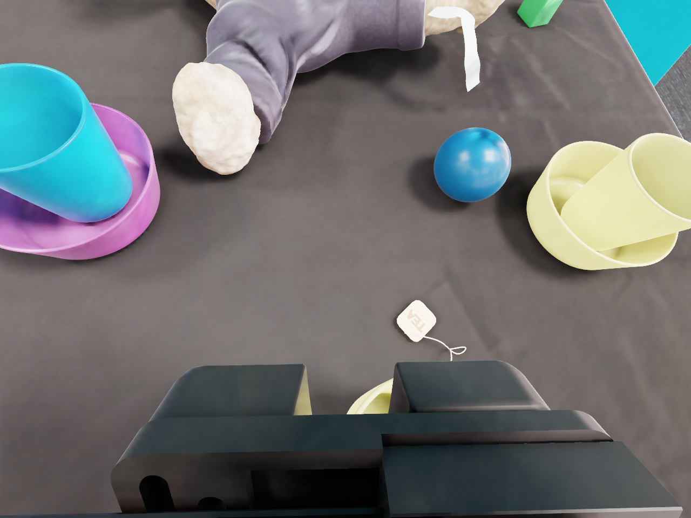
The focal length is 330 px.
Q: What is the depth value of the white tea bag at column 418, row 314?
A: 26.2 centimeters
Q: Which is more close to camera, the surface at column 101, row 159 or the blue ball at column 481, row 171?
A: The surface at column 101, row 159
Q: Is the surface at column 185, row 434 more in the foreground than the blue cup at column 62, row 141? Yes or no?
A: Yes
Q: Tell me how far into the scene the surface at column 531, row 147 sits, measured from the camera.
A: 34.4 centimeters
Q: How far does the surface at column 238, row 25 lie from the point of view of this shot?
A: 24.9 centimeters
Q: Which one is closer up, the surface at column 336, row 90 or the surface at column 392, row 433?
A: The surface at column 392, row 433
Q: How far apart, point to point, are the blue ball at column 481, row 171 and the blue cup at column 62, row 141?
A: 31.6 centimeters
Q: For the log: distance between the white tea bag at column 418, row 314 and the surface at column 185, row 434?
A: 23.8 centimeters
